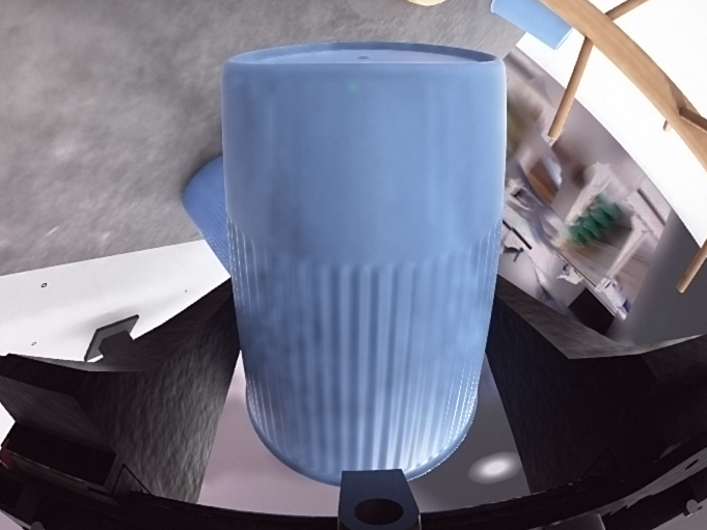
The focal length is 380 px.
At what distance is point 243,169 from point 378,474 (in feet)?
0.185

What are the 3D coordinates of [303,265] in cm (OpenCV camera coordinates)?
(-0.9, 0.0, 6.4)

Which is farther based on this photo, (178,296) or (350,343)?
(178,296)

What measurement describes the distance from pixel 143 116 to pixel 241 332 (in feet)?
0.477

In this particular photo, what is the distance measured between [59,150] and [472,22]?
50.9 centimetres

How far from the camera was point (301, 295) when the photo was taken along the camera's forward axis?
67 millimetres

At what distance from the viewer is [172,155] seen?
213 millimetres

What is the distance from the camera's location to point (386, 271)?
6.3 centimetres

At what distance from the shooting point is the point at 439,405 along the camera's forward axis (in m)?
0.089

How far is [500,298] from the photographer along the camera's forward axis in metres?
0.102

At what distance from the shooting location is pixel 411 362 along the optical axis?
0.075 meters

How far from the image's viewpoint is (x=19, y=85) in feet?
0.304

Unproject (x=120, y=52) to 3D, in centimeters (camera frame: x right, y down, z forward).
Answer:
(-10.2, -9.1, 12.4)

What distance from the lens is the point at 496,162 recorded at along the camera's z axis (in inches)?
2.50

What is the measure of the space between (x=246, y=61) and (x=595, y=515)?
0.101 meters

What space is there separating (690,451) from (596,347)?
3.7 cm

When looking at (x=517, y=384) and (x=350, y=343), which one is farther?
(x=517, y=384)

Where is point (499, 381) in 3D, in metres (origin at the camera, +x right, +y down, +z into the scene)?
(0.044, 0.036, 0.105)

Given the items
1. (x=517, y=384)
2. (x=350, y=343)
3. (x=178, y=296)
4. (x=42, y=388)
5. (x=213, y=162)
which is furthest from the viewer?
(x=178, y=296)

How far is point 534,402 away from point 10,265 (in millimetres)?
254

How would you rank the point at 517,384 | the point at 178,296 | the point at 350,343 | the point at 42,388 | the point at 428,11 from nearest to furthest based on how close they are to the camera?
the point at 42,388 < the point at 350,343 < the point at 517,384 < the point at 428,11 < the point at 178,296

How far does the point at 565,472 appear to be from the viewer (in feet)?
0.234

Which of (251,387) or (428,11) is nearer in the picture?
(251,387)
